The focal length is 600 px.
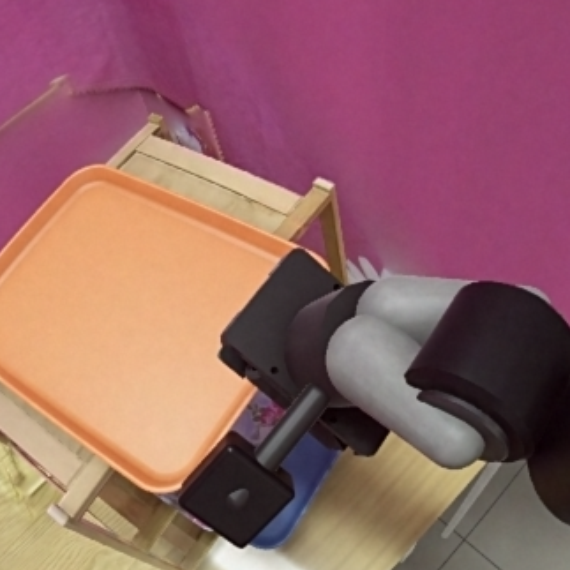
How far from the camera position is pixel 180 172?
58.3cm

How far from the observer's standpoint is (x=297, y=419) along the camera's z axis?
0.893ft

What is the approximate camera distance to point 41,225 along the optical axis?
557mm

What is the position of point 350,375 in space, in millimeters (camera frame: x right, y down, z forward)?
(26, 36, 240)

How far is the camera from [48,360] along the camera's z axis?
0.47 metres

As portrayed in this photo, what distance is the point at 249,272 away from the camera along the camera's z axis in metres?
0.49

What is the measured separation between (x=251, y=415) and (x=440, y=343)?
38.1 cm

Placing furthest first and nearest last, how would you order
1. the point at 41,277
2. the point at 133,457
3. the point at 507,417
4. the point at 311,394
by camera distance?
the point at 41,277
the point at 133,457
the point at 311,394
the point at 507,417

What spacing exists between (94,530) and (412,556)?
1059 mm

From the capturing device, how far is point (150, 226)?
1.764 ft

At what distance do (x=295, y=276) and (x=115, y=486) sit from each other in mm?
353

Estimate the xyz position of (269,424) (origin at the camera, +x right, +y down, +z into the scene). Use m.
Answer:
(-0.015, 0.132, 0.562)

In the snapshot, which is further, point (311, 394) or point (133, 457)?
point (133, 457)

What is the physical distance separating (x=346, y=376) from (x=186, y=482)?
0.323 ft

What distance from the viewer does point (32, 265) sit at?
536mm

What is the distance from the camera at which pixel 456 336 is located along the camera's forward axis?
21.0 cm

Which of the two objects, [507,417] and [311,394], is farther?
[311,394]

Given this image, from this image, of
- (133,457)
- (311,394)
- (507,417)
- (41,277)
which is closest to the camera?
(507,417)

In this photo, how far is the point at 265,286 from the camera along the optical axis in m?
0.30

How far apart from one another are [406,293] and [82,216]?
40.1 centimetres

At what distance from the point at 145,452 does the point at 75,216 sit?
25.9cm

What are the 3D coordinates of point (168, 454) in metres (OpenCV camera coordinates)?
(-0.084, 0.119, 0.415)
